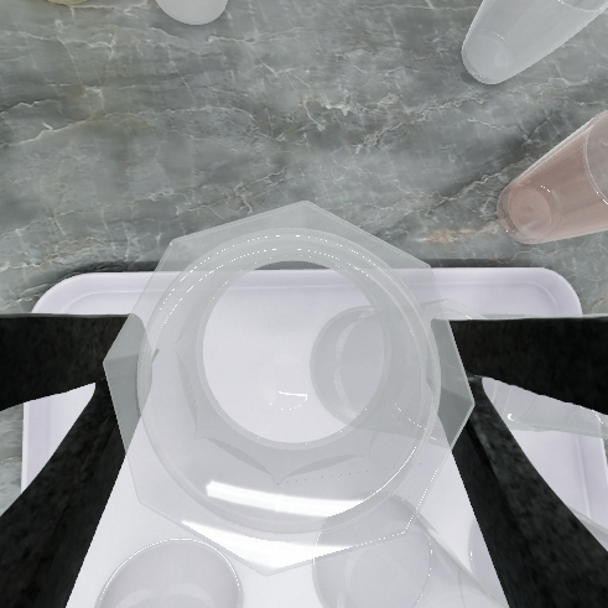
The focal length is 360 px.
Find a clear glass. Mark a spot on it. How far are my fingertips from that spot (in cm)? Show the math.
Where the fingertips would meet: at (288, 353), depth ≈ 8.9 cm
Clear glass: at (275, 456), depth ≈ 6.5 cm
Forward = object depth - fingertip depth = 6.5 - 8.9 = -2.4 cm
Right of the fingertips ≈ -0.2 cm
Down from the fingertips ≈ 1.6 cm
Straight-line distance = √(forward² + right² + down²) = √((-2.4)² + (-0.2)² + 1.6²) = 2.9 cm
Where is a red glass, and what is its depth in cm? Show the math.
Location: (562, 197)
Edge pixels: (574, 132), (596, 232)
Span in pixels = √((596 - 574)² + (232 - 132)²) = 102 px
True span ≈ 6.6 cm
Depth = focal length × true span / span in pixels = 360 × 6.6 / 102 = 23.3 cm
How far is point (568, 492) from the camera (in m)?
0.266
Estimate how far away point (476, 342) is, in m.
0.065
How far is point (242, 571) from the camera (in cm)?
21.3
